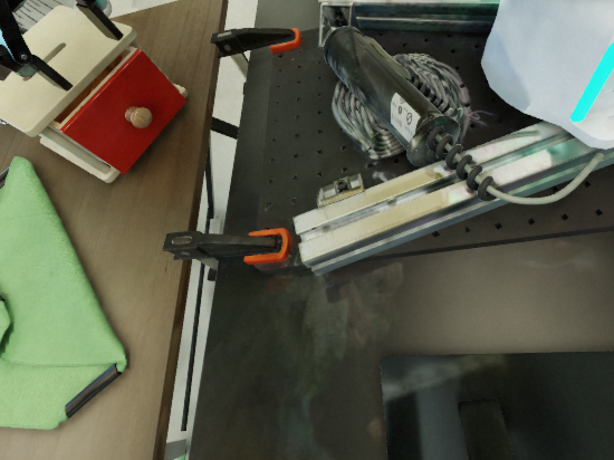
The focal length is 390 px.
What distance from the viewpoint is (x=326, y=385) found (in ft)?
1.063

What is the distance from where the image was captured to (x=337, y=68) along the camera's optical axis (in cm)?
37.3

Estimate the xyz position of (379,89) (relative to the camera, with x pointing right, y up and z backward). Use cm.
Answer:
(6.7, 12.9, -33.4)

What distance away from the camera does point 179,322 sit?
408 mm

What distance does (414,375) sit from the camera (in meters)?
0.297

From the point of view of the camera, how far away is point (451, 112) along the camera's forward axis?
34.8 centimetres

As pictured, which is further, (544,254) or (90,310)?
(90,310)

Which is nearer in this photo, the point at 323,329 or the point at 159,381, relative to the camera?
the point at 323,329

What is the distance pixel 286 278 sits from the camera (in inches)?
14.45

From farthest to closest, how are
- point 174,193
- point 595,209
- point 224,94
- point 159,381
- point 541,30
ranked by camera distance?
point 224,94 > point 174,193 > point 159,381 > point 595,209 > point 541,30

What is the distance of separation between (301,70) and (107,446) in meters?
0.390

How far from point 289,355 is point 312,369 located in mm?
22

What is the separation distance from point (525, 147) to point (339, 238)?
16.1 cm

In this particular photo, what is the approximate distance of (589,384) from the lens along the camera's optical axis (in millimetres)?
257

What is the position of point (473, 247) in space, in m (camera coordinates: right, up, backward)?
(0.139, -0.011, -0.315)

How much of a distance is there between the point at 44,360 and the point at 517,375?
16.11 inches

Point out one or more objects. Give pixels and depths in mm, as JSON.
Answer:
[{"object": "drawer", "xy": [142, 111], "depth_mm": 434}, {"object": "green cloth", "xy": [31, 296], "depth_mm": 461}, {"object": "dark cylinder", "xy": [364, 76], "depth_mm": 343}]

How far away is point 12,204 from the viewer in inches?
20.54
